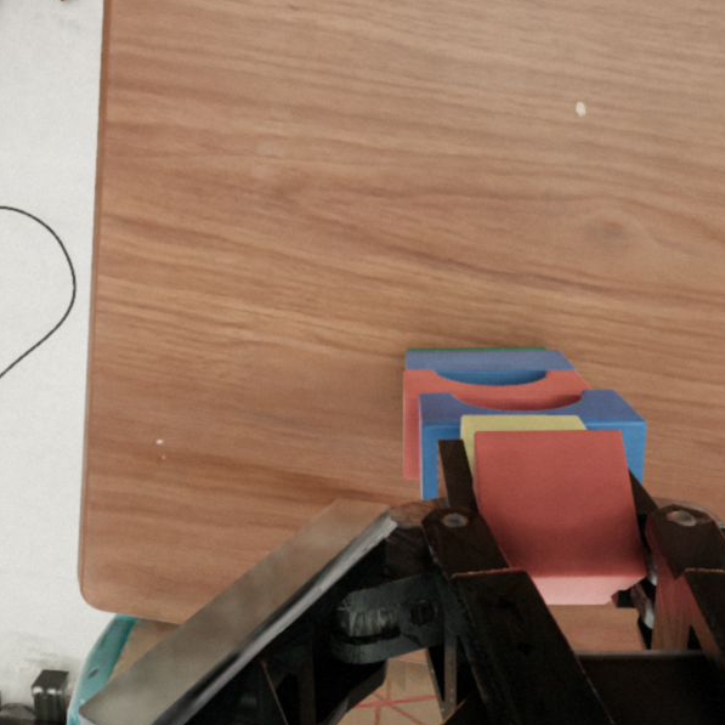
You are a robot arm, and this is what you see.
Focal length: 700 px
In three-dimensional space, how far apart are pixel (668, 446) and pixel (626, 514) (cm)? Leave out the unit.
20

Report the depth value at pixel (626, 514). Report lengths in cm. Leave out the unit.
13

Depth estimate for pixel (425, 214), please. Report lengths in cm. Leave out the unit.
29

